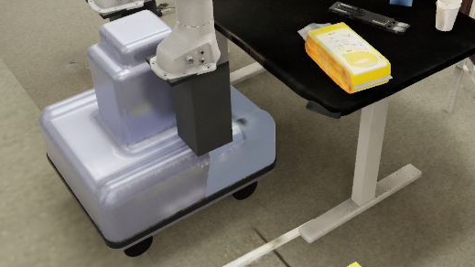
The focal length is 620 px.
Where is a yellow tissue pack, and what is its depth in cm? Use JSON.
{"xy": [342, 58], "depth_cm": 179.2}
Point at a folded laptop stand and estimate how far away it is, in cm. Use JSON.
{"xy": [345, 10], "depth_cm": 214.5}
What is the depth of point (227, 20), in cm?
215.0
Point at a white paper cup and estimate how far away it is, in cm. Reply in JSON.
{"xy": [446, 19], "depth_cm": 199.7}
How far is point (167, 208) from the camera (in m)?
2.167
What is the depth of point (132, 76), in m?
2.025
